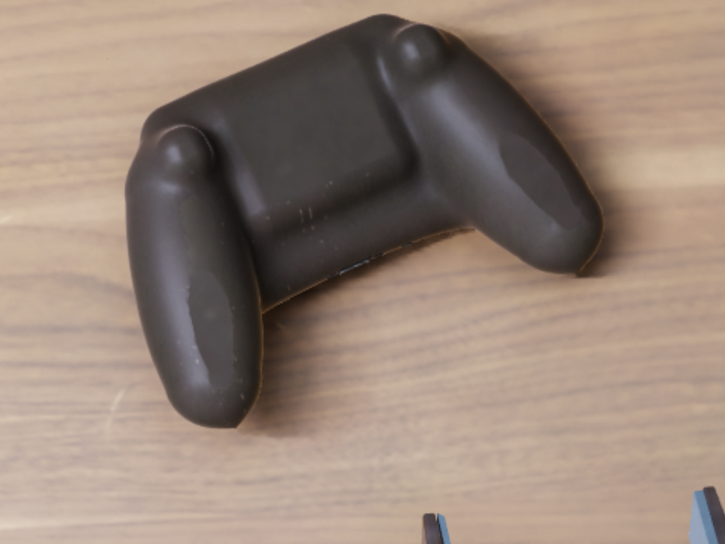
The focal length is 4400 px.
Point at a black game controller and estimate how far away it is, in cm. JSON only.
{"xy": [348, 169], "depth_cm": 146.6}
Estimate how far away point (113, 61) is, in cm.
152.4
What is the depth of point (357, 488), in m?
1.478
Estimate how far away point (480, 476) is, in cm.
147.8
